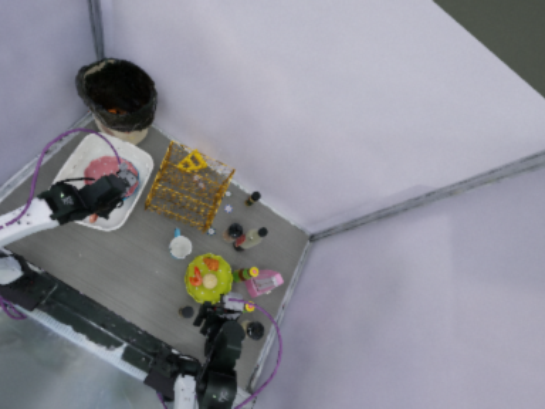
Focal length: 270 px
| line length the green plate @ (202, 290) to the tall clear bottle @ (257, 237) | 31.3 centimetres |
| line length the trash bin @ (117, 83) to the spot at pixel (376, 313) | 121.8 centimetres |
| line length the spot at pixel (514, 227) to the spot at pixel (490, 128) | 23.0 centimetres |
